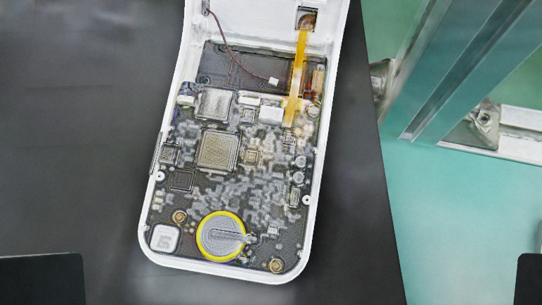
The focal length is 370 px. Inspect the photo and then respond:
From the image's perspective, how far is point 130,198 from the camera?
17.1 centimetres

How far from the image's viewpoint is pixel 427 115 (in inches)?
8.83

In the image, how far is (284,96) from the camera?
0.569ft

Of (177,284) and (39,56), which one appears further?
(39,56)

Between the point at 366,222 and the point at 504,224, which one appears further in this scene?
the point at 504,224

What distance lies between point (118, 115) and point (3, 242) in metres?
0.074

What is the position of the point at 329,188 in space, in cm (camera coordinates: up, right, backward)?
(-1.7, 2.8, -17.4)

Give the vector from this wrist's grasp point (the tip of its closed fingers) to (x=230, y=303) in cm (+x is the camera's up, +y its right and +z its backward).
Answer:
(-3.6, -2.3, -7.9)

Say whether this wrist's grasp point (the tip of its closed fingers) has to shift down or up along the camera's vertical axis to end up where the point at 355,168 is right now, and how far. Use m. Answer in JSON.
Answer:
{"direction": "up", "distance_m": 0.020}

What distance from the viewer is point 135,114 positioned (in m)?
0.184

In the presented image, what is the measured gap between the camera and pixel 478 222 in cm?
23.6

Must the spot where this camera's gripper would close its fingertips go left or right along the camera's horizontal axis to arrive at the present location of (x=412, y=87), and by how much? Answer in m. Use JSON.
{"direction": "right", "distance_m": 0.066}

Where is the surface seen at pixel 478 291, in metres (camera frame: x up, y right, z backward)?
(-0.083, 0.125, -0.223)

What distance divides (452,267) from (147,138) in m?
0.194

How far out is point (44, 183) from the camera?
0.173 m

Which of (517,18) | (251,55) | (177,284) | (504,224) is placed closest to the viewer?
(517,18)

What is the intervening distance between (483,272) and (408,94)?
0.122m

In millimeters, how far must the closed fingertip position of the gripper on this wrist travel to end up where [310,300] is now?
88

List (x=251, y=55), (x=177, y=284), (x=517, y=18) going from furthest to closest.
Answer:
(x=251, y=55), (x=177, y=284), (x=517, y=18)

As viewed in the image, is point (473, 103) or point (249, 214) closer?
point (249, 214)

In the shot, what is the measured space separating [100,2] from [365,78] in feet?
0.480

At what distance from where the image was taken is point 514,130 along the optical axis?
255mm

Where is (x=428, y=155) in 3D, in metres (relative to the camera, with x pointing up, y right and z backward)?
(-0.002, 0.107, -0.252)

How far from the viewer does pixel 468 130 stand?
0.227 m

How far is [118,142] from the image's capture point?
179 millimetres

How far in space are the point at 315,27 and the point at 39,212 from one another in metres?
0.154

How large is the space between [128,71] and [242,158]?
0.257 ft
